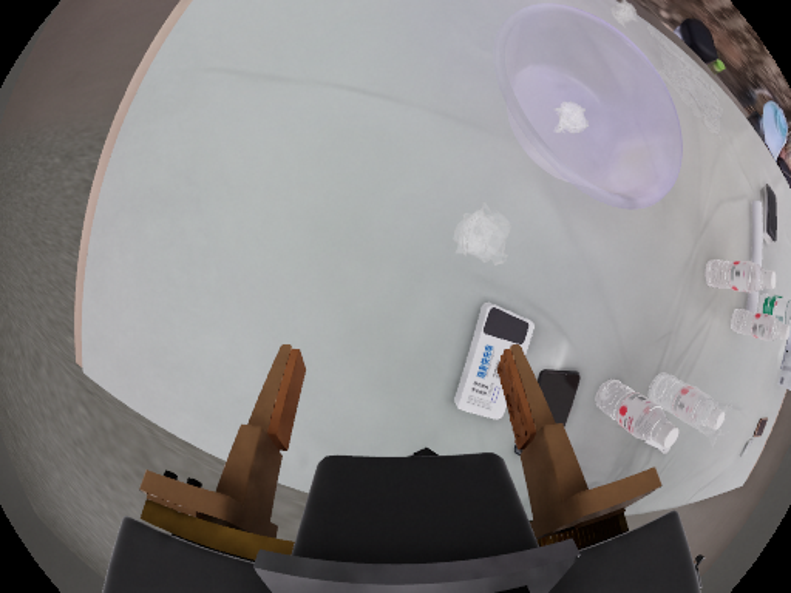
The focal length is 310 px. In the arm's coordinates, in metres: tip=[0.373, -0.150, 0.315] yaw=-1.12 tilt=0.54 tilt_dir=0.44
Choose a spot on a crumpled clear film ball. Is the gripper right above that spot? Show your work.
Crumpled clear film ball: pixel (481, 240)
Spot straight below the gripper: (395, 286)
Gap right in the image ≈ 0.103 m
Gap up in the image ≈ 0.060 m
Image right, in the arm's axes = (cos(yaw), sin(yaw)) = (cos(-1.12), sin(-1.12)) = (0.436, -0.900)
Image up, in the arm's axes = (-sin(yaw), cos(yaw)) = (0.900, 0.436)
Move = gap right × image right + gap up × image up = 0.103 × (0.436, -0.900) + 0.060 × (0.900, 0.436) = (0.099, -0.067) m
Target = tip + move = (0.373, -0.150) + (0.099, -0.067) = (0.472, -0.217) m
Distance to move = √(0.099² + (-0.067)²) = 0.120 m
Lined up (within 0.02 m)? 0.120 ≥ 0.02, so no
